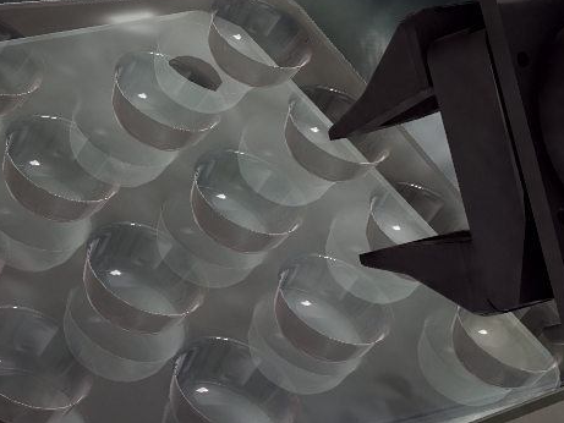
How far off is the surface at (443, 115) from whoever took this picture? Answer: Looking through the camera, the surface at (443, 115) is about 0.623 meters away.
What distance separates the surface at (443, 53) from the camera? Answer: Along the camera's viewing axis, the surface at (443, 53) is 0.619 meters out.
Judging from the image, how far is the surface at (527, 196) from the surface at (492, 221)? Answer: The estimated distance from the surface at (492, 221) to the surface at (527, 196) is 0.011 meters.
